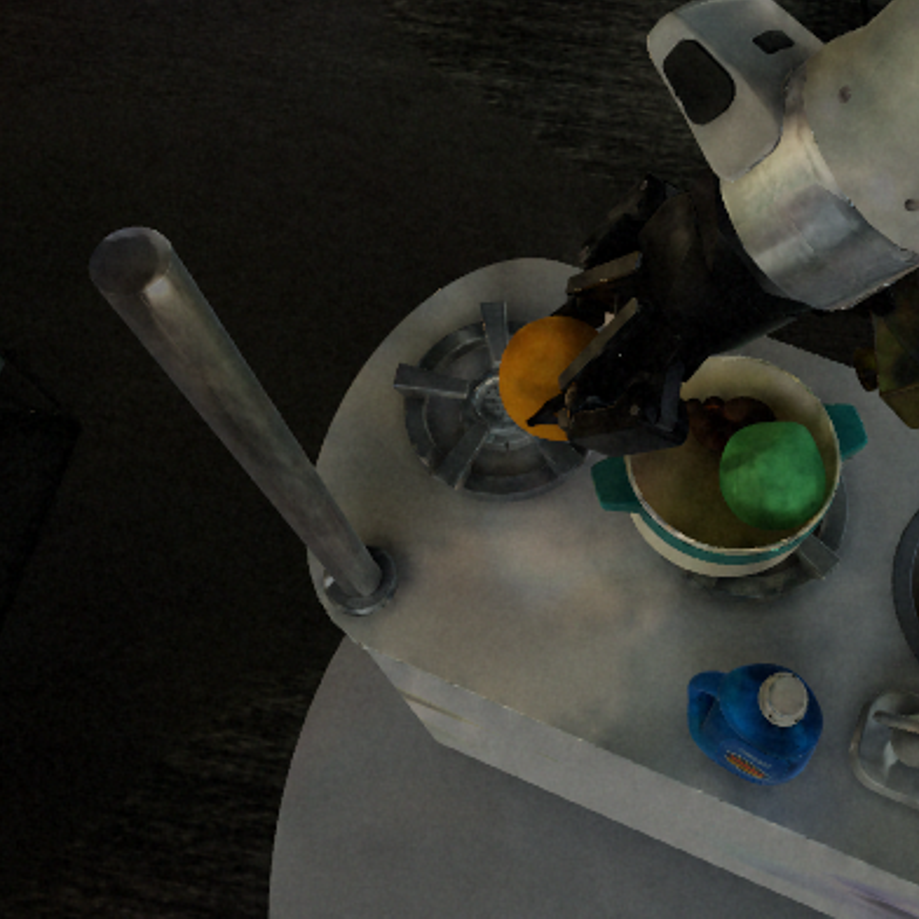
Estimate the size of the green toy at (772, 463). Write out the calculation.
Actual size: about 6.2 cm
Endpoints: (772, 421), (772, 529)
Size in the image = 529 - 421 = 108 px
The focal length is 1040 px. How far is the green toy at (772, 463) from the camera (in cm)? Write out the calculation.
Depth = focal length * actual size / size in the image = 1040 * 6.2 / 108 = 59.7 cm
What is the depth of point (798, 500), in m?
0.584
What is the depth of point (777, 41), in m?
0.388
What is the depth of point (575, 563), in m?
0.650
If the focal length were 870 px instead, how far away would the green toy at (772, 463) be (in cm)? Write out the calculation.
Depth = focal length * actual size / size in the image = 870 * 6.2 / 108 = 49.9 cm
